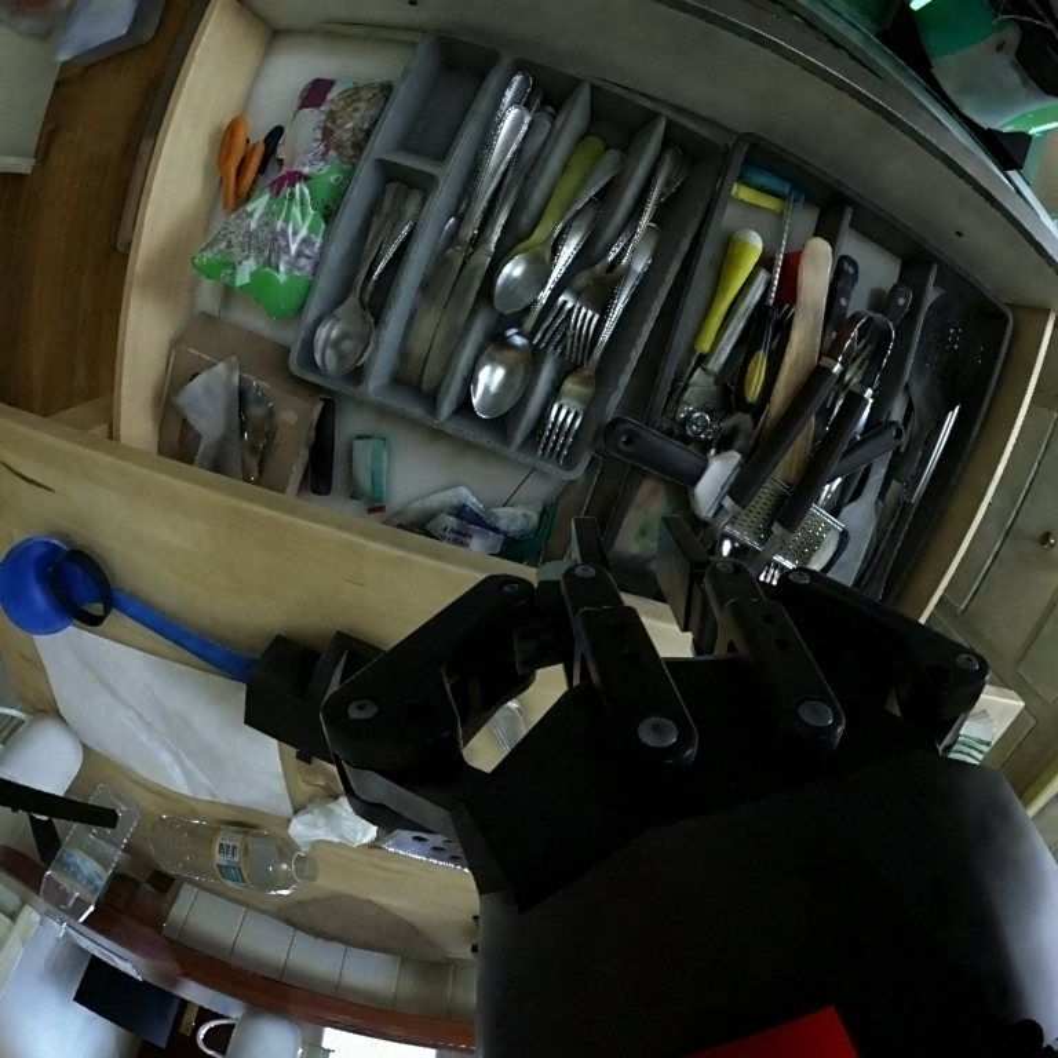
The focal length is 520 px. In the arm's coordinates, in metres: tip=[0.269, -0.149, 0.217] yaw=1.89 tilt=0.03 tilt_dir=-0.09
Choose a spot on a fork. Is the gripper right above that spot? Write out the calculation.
Fork: at (568, 294)
Where the gripper would land: (572, 394)
Offset right in the picture ≈ -0.004 m
Offset up in the picture ≈ 0.081 m
Picture right, in the arm's axes = (cos(yaw), sin(yaw)) = (cos(1.89), sin(1.89)) = (-0.314, 0.949)
Picture up, in the arm's axes = (-sin(yaw), cos(yaw)) = (-0.949, -0.314)
Move = offset right × picture right + offset up × picture up = -0.004 × (-0.314, 0.949) + 0.081 × (-0.949, -0.314) = (-0.076, -0.029) m
Goal = tip + move = (0.269, -0.149) + (-0.076, -0.029) = (0.193, -0.178) m
Length of the move = √((-0.076)² + (-0.029)²) = 0.081 m
Lined up (within 0.02 m)? 0.081 ≥ 0.02, so no
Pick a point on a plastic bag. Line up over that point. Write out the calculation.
Plastic bag: at (270, 269)
Where the gripper would land: (572, 394)
Offset right in the picture ≈ -0.225 m
Offset up in the picture ≈ 0.117 m
Picture right, in the arm's axes = (cos(yaw), sin(yaw)) = (cos(1.89), sin(1.89)) = (-0.314, 0.949)
Picture up, in the arm's axes = (-sin(yaw), cos(yaw)) = (-0.949, -0.314)
Move = offset right × picture right + offset up × picture up = -0.225 × (-0.314, 0.949) + 0.117 × (-0.949, -0.314) = (-0.040, -0.250) m
Goal = tip + move = (0.269, -0.149) + (-0.040, -0.250) = (0.229, -0.399) m
Length of the move = √((-0.040)² + (-0.250)²) = 0.253 m
Lined up to begin with (within 0.02 m)? 0.253 ≥ 0.02, so no
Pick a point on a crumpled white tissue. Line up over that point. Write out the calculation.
Crumpled white tissue: at (340, 828)
Where the gripper would land: (572, 394)
Offset right in the picture ≈ -0.186 m
Offset up in the picture ≈ -0.284 m
Picture right, in the arm's axes = (cos(yaw), sin(yaw)) = (cos(1.89), sin(1.89)) = (-0.314, 0.949)
Picture up, in the arm's axes = (-sin(yaw), cos(yaw)) = (-0.949, -0.314)
Move = offset right × picture right + offset up × picture up = -0.186 × (-0.314, 0.949) + (-0.284) × (-0.949, -0.314) = (0.328, -0.087) m
Goal = tip + move = (0.269, -0.149) + (0.328, -0.087) = (0.597, -0.236) m
Length of the move = √(0.328² + (-0.087)²) = 0.339 m
Lined up to begin with (within 0.02 m)? 0.339 ≥ 0.02, so no
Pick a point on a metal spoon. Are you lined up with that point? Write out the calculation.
Metal spoon: at (389, 248)
Where the gripper would land: (572, 394)
Offset right in the picture ≈ -0.141 m
Offset up in the picture ≈ 0.125 m
Picture right, in the arm's axes = (cos(yaw), sin(yaw)) = (cos(1.89), sin(1.89)) = (-0.314, 0.949)
Picture up, in the arm's axes = (-sin(yaw), cos(yaw)) = (-0.949, -0.314)
Move = offset right × picture right + offset up × picture up = -0.141 × (-0.314, 0.949) + 0.125 × (-0.949, -0.314) = (-0.074, -0.173) m
Goal = tip + move = (0.269, -0.149) + (-0.074, -0.173) = (0.195, -0.322) m
Length of the move = √((-0.074)² + (-0.173)²) = 0.188 m
Lined up (within 0.02 m)? 0.188 ≥ 0.02, so no
